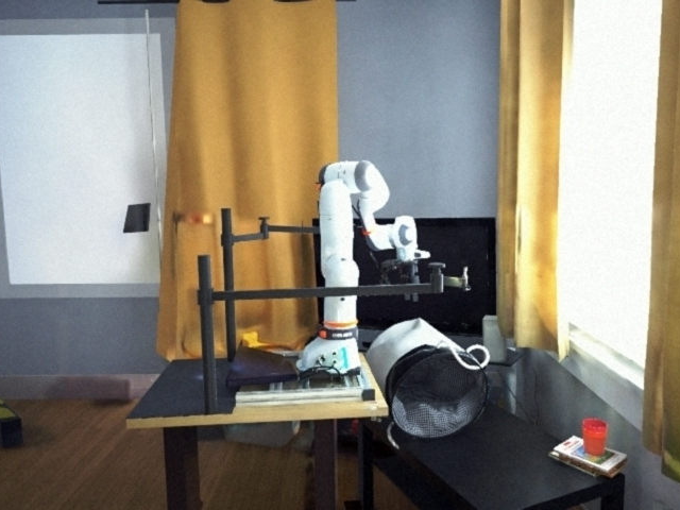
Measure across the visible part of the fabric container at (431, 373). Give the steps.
True span ≈ 51.8 cm
Edges: (415, 318), (450, 436)
Span in the image = sqrt((450 - 415)^2 + (436 - 318)^2) = 123 px
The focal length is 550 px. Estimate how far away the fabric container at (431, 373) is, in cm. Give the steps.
Distance = focal length * true span / span in the image = 550 * 51.8 / 123 = 231.6 cm
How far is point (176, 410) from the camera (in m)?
1.66
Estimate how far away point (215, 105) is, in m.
3.27
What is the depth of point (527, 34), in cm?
216.5
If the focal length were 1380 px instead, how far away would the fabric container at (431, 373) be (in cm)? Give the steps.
Distance = focal length * true span / span in the image = 1380 * 51.8 / 123 = 581.2 cm
